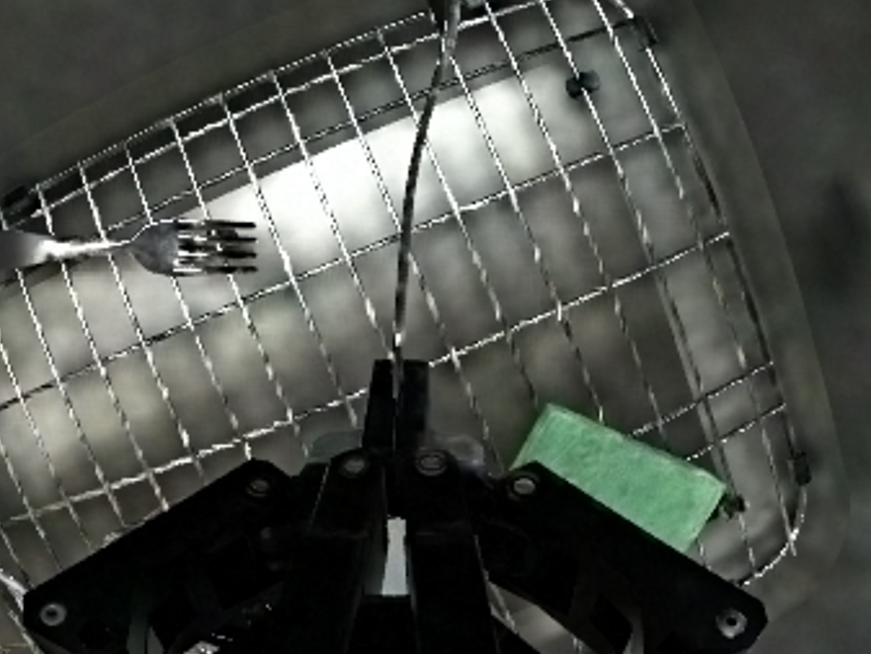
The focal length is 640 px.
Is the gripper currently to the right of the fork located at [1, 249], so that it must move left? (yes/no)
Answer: yes
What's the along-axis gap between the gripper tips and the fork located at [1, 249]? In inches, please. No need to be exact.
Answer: around 5 inches
